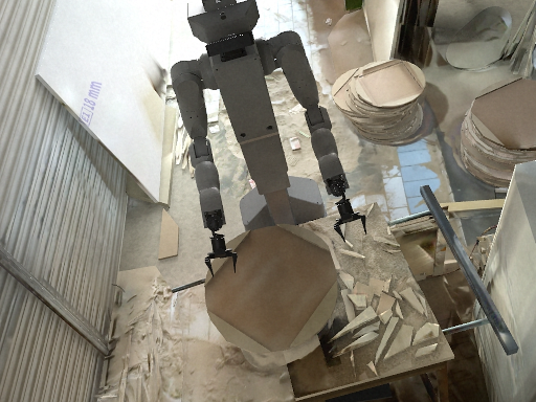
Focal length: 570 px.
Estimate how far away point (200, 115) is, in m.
2.454
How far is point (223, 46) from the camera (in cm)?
205.7
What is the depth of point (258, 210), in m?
3.303
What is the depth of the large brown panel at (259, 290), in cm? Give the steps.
Actual size ≈ 58.9 cm
Opposite edges: (205, 301), (337, 276)
Size in the image = √((337 - 205)² + (301 - 276)²) = 134 px
Distance = focal length × actual size / size in the image = 570 × 58.9 / 134 = 250.5 cm
